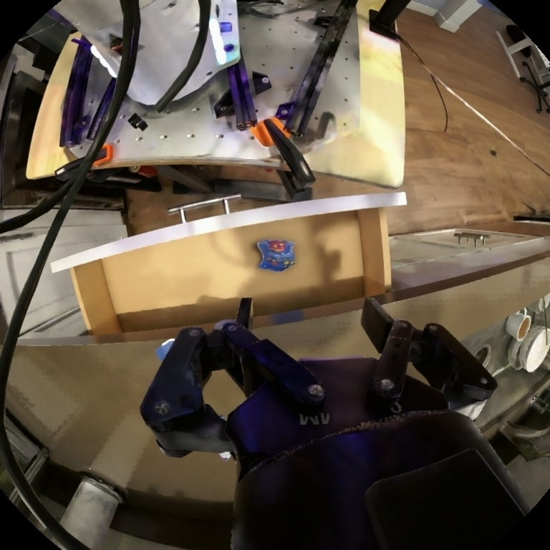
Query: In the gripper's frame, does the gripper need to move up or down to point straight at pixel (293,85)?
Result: up
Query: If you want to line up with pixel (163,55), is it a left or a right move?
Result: left
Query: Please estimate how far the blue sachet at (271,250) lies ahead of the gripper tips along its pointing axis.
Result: approximately 0.238 metres
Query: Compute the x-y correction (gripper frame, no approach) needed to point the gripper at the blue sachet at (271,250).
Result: 0.023 metres left / 0.013 metres down
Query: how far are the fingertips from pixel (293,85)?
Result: approximately 0.293 metres
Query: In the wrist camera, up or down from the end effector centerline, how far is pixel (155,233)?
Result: 0.034 metres up
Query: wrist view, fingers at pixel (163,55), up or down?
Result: up
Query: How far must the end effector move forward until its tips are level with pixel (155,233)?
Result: approximately 0.148 metres
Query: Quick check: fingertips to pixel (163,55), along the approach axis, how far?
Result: approximately 0.053 metres
